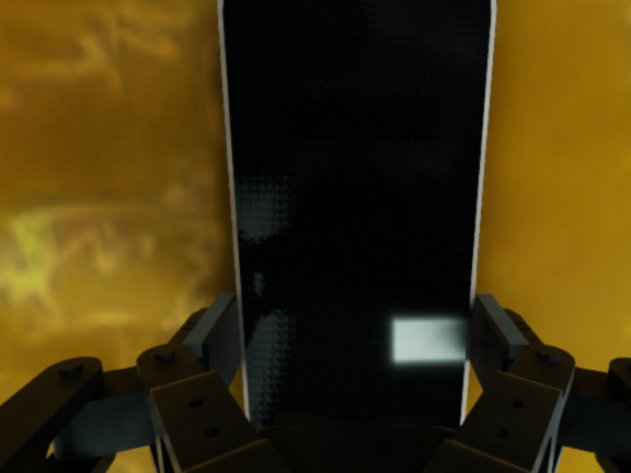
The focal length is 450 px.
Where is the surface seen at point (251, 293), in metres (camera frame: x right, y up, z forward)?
(-0.019, -0.018, 0.140)

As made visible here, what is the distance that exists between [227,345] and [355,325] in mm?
39

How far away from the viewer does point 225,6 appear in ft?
0.39

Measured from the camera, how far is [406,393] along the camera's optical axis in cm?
14.5

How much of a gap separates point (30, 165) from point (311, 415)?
13.2 cm

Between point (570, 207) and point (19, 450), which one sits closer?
point (19, 450)

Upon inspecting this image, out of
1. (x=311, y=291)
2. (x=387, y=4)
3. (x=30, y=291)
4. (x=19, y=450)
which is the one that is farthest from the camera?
(x=30, y=291)

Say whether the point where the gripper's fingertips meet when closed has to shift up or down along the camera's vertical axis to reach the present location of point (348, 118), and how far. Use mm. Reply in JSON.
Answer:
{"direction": "up", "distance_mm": 61}

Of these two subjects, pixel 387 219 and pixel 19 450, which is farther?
pixel 387 219

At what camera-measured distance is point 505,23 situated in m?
0.13

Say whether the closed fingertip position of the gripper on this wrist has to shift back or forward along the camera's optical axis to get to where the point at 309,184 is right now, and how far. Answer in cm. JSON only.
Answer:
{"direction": "back", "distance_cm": 2.2}

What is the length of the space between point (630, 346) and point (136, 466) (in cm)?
19.9

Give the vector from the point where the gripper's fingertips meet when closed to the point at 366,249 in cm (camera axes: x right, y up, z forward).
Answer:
(0.2, 2.4, -1.8)

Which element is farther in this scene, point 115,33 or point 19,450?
point 115,33

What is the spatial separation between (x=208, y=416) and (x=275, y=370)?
0.07 metres

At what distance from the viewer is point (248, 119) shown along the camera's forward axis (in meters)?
0.13

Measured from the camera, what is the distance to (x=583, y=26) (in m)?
0.13

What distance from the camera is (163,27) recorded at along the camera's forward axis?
14.3 cm

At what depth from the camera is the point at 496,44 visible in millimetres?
134

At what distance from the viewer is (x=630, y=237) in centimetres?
14.6

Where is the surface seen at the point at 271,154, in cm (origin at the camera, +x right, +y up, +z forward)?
(-1.2, 2.3, 12.8)

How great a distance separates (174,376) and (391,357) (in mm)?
70

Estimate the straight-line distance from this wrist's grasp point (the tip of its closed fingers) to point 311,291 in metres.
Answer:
0.02

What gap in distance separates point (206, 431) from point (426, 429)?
0.126 feet

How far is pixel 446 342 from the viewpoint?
0.456 feet

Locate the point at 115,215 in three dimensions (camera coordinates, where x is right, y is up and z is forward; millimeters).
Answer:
(-68, 7, 161)

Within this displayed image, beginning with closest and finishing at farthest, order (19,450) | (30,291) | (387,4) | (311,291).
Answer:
(19,450) → (387,4) → (311,291) → (30,291)
